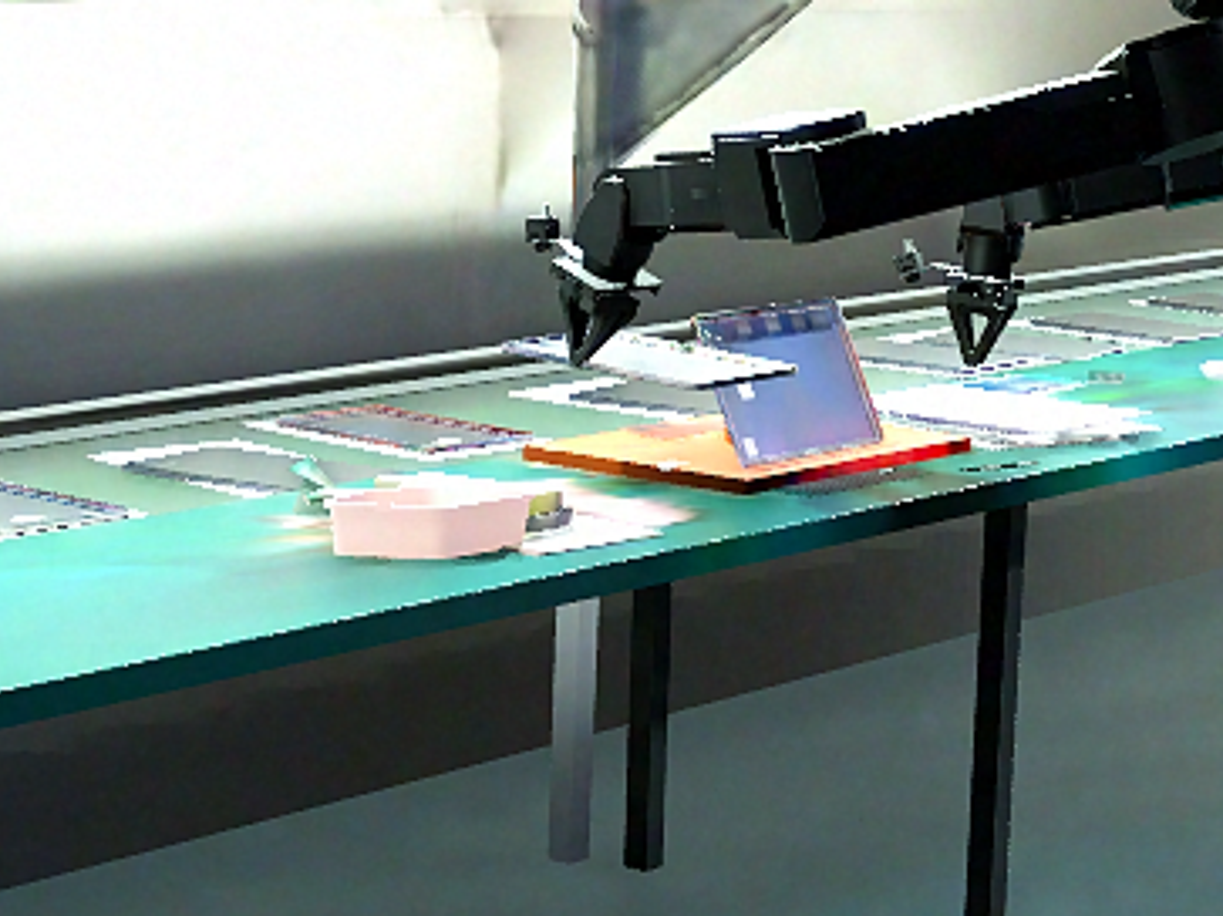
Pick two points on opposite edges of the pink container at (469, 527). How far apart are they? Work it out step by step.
Physical size ≈ 18.8 cm
Edges: (331, 521), (525, 521)
Size in the image = 525 − 331 = 194 px
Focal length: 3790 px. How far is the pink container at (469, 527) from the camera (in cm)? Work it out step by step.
Distance = focal length × physical size / size in the image = 3790 × 18.8 / 194 = 367.3 cm
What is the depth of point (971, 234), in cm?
419.9
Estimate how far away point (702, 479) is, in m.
3.89
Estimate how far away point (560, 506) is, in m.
3.63
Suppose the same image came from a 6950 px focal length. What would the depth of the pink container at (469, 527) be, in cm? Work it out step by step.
Distance = focal length × physical size / size in the image = 6950 × 18.8 / 194 = 673.5 cm
